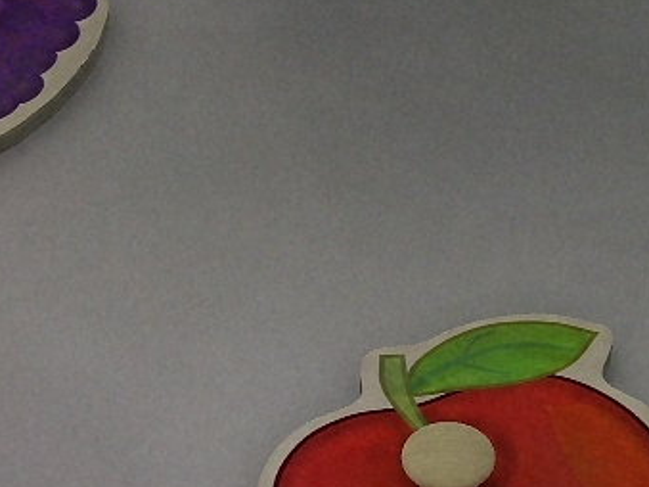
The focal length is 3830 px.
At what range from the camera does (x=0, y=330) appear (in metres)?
0.571

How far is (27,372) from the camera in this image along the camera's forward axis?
564 mm

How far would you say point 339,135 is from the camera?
0.605 m

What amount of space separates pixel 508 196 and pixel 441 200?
10mm

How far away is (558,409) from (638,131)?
0.070 m

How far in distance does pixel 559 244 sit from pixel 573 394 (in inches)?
1.49

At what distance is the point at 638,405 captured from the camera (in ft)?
1.812

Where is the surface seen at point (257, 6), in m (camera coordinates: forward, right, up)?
(0.630, -0.011, 0.039)

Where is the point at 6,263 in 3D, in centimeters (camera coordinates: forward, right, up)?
(58.2, -4.8, -0.3)

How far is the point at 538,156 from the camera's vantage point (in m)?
0.601

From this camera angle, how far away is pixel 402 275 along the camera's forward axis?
58.0cm

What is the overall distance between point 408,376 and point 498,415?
0.015 metres

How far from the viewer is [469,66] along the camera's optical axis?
618 mm

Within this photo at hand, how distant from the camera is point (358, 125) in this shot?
0.607 meters

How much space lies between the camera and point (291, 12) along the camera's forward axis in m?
0.629

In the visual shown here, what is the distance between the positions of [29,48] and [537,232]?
0.090 meters

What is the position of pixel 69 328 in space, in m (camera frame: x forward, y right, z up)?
(0.571, -0.038, -0.013)
